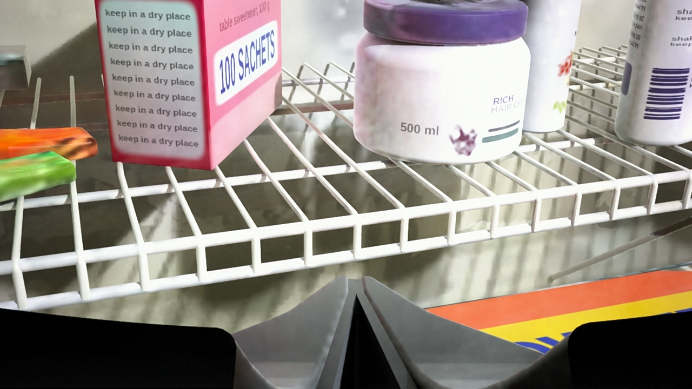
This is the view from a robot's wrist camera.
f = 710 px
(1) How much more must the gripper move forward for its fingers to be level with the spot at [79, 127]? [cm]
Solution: 27.6 cm
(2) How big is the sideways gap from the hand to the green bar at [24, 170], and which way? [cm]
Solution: left by 16.3 cm
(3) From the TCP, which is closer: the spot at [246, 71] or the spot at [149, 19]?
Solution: the spot at [149, 19]
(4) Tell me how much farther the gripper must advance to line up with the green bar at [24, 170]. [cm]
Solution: 20.5 cm
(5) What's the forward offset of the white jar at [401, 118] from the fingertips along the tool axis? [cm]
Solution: 26.0 cm
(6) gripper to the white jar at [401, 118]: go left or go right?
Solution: right
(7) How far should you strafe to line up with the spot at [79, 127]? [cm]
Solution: left by 16.1 cm
